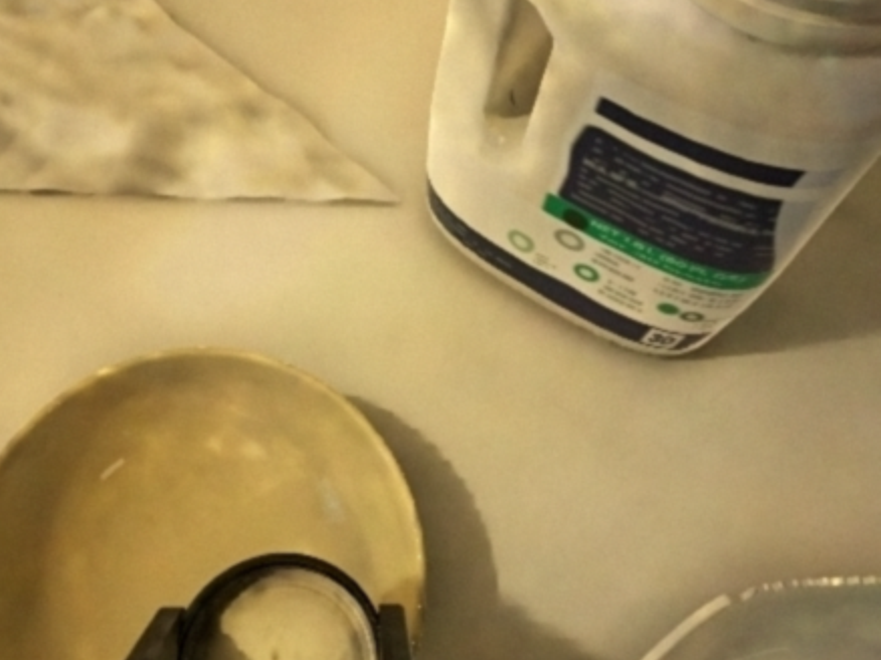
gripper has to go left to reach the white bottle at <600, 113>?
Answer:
No.
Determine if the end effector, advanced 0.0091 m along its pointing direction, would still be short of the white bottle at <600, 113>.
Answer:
Yes.
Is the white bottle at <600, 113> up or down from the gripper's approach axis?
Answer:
Up.
